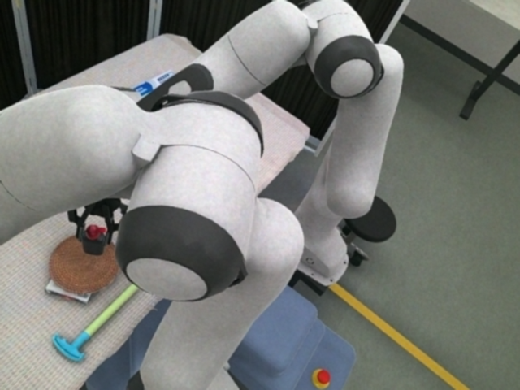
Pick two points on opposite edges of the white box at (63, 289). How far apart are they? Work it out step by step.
True span ≈ 10.0 cm
Endpoints: (47, 284), (90, 299)
Span in the image = √((90 − 47)² + (299 − 284)²) = 46 px
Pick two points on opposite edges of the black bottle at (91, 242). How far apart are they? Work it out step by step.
True span ≈ 4.5 cm
Endpoints: (82, 241), (103, 244)
Span in the image = √((103 − 82)² + (244 − 241)²) = 21 px
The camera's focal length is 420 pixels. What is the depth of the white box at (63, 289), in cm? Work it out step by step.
Depth = focal length × true span / span in the image = 420 × 10.0 / 46 = 91.3 cm
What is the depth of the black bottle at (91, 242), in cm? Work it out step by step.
Depth = focal length × true span / span in the image = 420 × 4.5 / 21 = 90.0 cm
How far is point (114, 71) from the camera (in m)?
1.44
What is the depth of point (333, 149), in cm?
88.1
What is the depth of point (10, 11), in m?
1.75
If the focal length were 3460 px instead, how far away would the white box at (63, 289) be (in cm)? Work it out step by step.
Depth = focal length × true span / span in the image = 3460 × 10.0 / 46 = 752.2 cm
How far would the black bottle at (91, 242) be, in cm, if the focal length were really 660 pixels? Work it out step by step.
Depth = focal length × true span / span in the image = 660 × 4.5 / 21 = 141.4 cm
